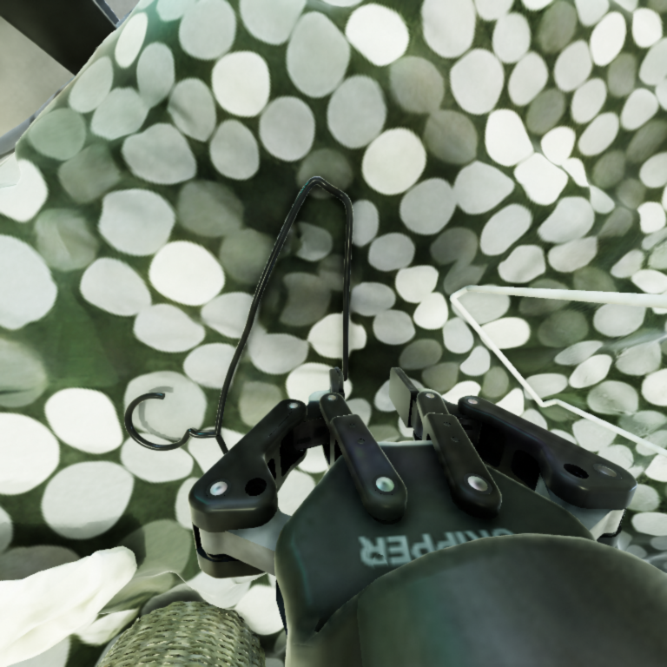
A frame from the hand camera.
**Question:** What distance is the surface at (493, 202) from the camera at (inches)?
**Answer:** 8.0in

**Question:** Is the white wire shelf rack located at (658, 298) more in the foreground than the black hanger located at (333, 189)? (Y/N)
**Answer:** Y

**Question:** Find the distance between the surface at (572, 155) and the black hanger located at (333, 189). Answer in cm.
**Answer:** 21.1cm

